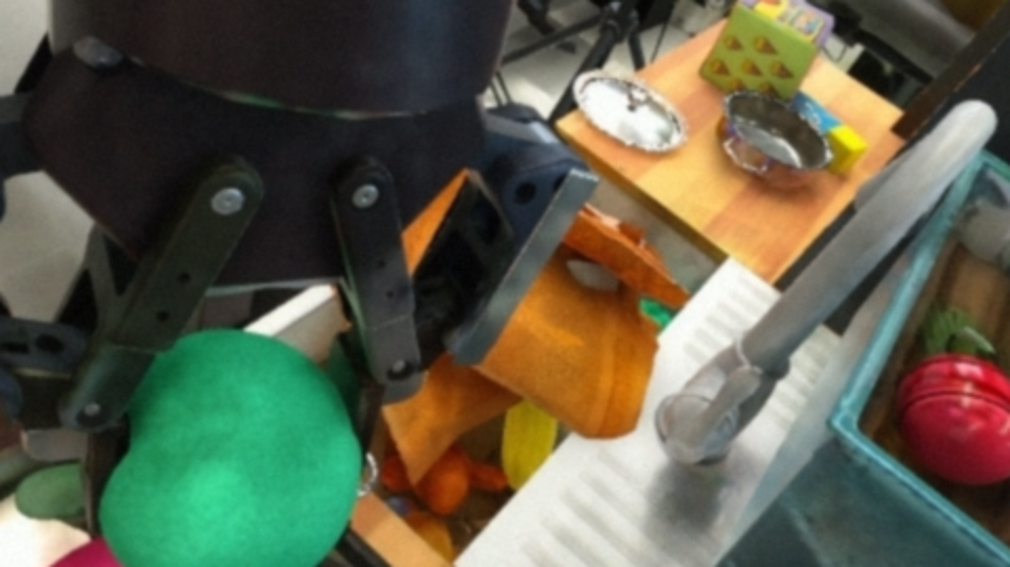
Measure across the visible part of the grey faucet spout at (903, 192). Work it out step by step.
Actual size ~ 15.1 cm
Endpoints: (743, 351), (990, 107)
Apparent size = sqrt((990 - 743)**2 + (351 - 107)**2) = 347 px
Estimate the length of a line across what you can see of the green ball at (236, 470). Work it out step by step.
Actual size ~ 5.4 cm
Endpoints: (130, 441), (354, 503)
Apparent size = sqrt((354 - 130)**2 + (503 - 441)**2) = 232 px
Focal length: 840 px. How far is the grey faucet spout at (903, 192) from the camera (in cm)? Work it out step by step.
Distance = focal length * actual size / apparent size = 840 * 15.1 / 347 = 36.6 cm
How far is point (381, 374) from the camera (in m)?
0.198
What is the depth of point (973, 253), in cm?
45.7
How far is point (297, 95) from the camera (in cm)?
11.6
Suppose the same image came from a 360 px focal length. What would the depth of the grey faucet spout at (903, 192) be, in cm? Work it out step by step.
Distance = focal length * actual size / apparent size = 360 * 15.1 / 347 = 15.7 cm
